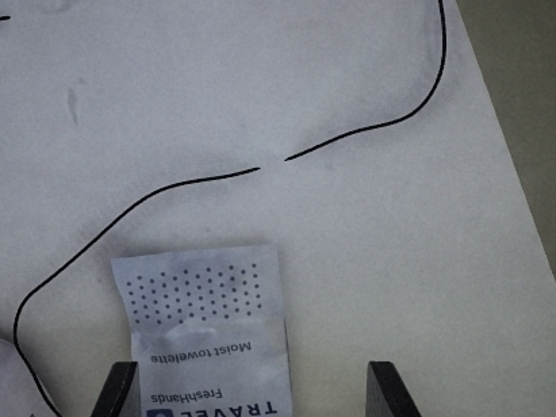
camera to the spot at (482,8) distance pls
No need to be exact. Spell it out. thirty-nine centimetres
So how far away from us is the small wipe sachet @ (209,320) in this picture? No need to be exact. Spell it out. twenty-two centimetres
Checking: how far is the spot at (20,7) from my camera right now? No need to be exact. Spell it out. twenty centimetres
Estimate the true distance between the spot at (144,26) and the small wipe sachet @ (209,320). No need to be exact. Spell it out. eleven centimetres
what is distance of the spot at (144,26) to the camera
No need to be exact. Spell it out. twenty centimetres
The spot at (512,127) vs the spot at (84,38), which is nearer the lens? the spot at (84,38)
depth check: the spot at (487,15) vs the spot at (311,69), which is farther the spot at (487,15)
